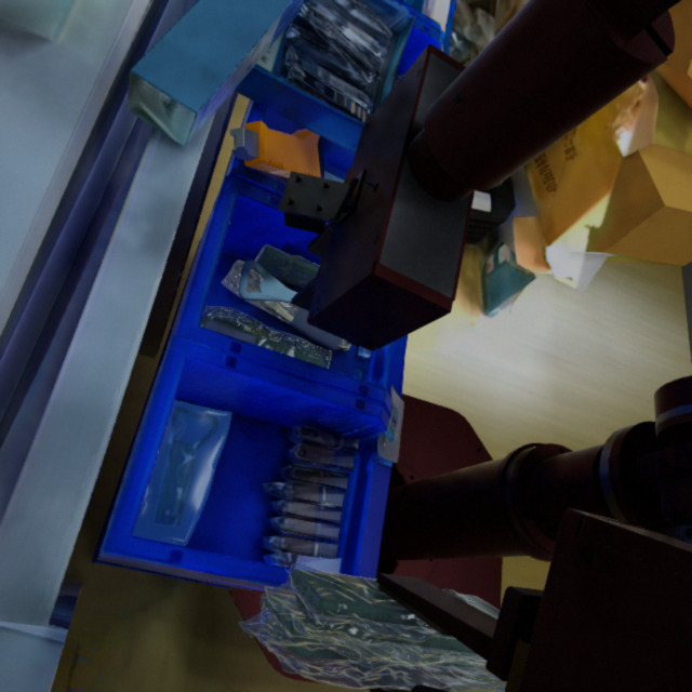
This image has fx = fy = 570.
Which has more distance from the camera: the blue carton @ [211, 71] or the surface at [255, 230]?
the surface at [255, 230]
For the log: distance between the blue carton @ [211, 71] and the surface at [598, 41]?
~219mm
What depth would a depth sensor at the camera report for the surface at [598, 41]?
~178mm
Of the two, the surface at [516, 137] and the surface at [573, 254], which is closest to the camera?
the surface at [516, 137]
Estimate the camera's range to the surface at [676, 14].
~1198mm
